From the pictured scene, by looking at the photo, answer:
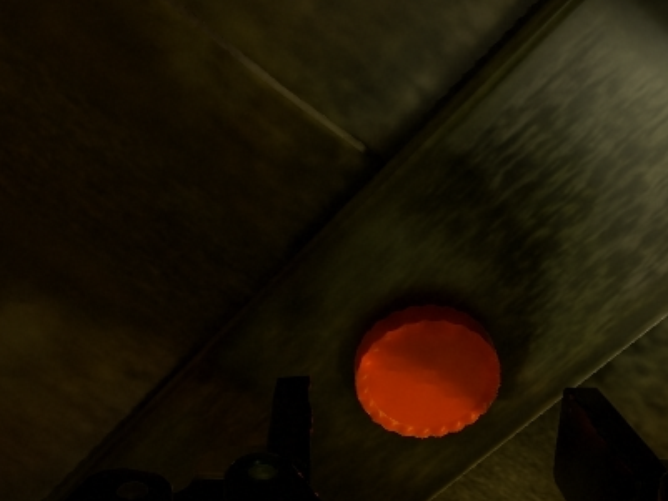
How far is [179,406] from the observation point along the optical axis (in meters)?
0.187

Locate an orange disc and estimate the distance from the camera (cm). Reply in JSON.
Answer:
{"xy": [440, 348], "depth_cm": 17.3}

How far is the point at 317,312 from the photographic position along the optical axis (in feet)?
0.577

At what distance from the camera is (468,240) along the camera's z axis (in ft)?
0.552

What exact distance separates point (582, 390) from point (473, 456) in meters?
0.043

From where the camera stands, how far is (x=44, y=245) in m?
0.173

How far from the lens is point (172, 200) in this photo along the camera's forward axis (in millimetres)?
169

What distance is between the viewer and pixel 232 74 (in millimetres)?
156

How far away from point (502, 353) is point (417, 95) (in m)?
0.063

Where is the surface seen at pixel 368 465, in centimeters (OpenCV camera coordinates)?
(0.9, 5.2, 19.7)

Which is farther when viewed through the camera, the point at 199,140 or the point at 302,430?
the point at 199,140

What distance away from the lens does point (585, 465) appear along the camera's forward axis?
151mm

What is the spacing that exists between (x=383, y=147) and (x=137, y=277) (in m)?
0.061

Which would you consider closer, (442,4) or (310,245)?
(442,4)

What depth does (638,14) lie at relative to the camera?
0.482 ft

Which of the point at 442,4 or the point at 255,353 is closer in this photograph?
the point at 442,4

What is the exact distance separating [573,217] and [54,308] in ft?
0.378

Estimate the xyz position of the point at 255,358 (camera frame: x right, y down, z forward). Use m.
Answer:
(-0.018, 0.024, 0.181)
